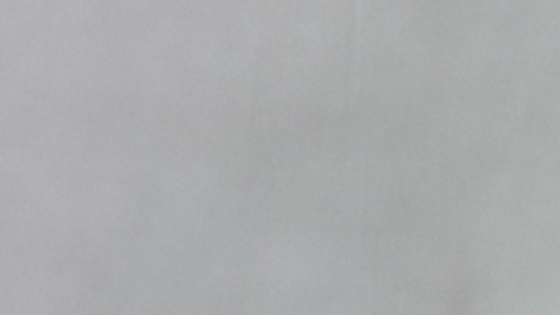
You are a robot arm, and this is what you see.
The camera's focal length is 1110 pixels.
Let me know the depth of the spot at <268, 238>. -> 253 mm.
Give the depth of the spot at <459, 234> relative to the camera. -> 249 mm.
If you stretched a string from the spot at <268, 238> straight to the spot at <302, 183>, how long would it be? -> 17 mm.
